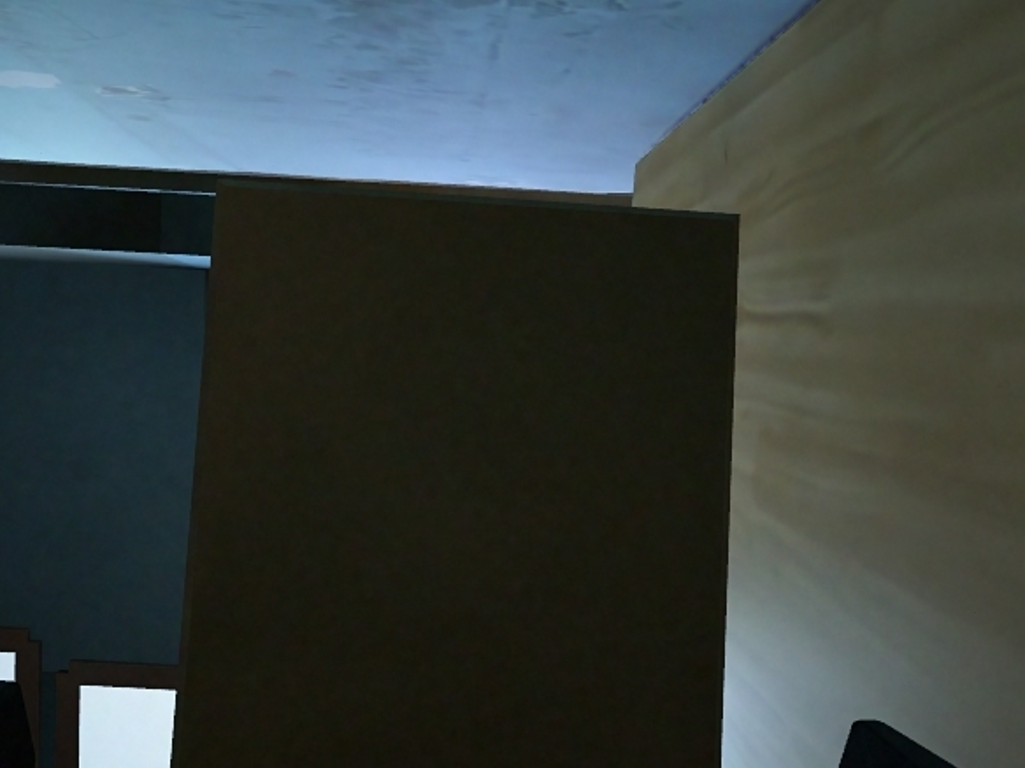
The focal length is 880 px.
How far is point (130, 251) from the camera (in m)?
1.728
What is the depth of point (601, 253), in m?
0.141
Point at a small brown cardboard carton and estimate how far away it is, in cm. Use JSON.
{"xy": [516, 437], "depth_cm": 13.8}
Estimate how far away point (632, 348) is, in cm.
14.0
